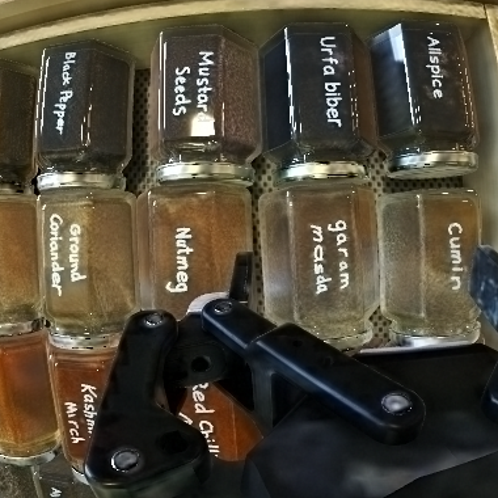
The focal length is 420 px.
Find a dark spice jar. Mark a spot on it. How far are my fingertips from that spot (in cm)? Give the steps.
Where the fingertips would meet: pixel (362, 257), depth ≈ 17.2 cm
Dark spice jar: pixel (304, 85), depth ≈ 23.9 cm
Ahead = object depth − fingertip depth = 23.9 − 17.2 = 6.7 cm
Right of the fingertips ≈ -2.0 cm
Down from the fingertips ≈ -9.5 cm
Total distance = √(ahead² + right² + down²) = √(6.7² + (-2.0)² + (-9.5)²) = 11.8 cm
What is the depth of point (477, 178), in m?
0.28
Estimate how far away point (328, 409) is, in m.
0.08
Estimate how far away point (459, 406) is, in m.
0.08
